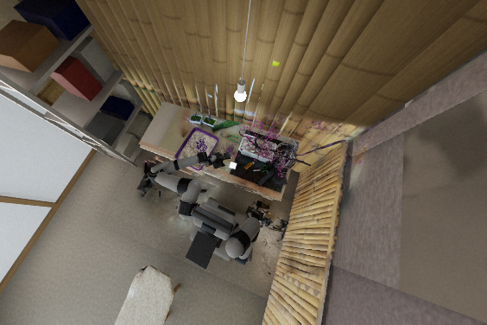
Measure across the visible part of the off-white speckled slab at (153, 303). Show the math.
Actual span: about 36.3 cm
Edge pixels: (128, 293), (169, 310)
Span in pixels = sqrt((169 - 128)^2 + (310 - 293)^2) = 44 px
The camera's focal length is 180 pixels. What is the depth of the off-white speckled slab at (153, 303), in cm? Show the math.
Depth = focal length * actual span / span in pixels = 180 * 36.3 / 44 = 148.5 cm
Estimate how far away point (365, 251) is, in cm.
84.6
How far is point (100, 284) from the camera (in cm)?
180.6
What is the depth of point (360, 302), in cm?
78.7
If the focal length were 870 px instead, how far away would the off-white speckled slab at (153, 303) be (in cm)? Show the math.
Depth = focal length * actual span / span in pixels = 870 * 36.3 / 44 = 717.7 cm
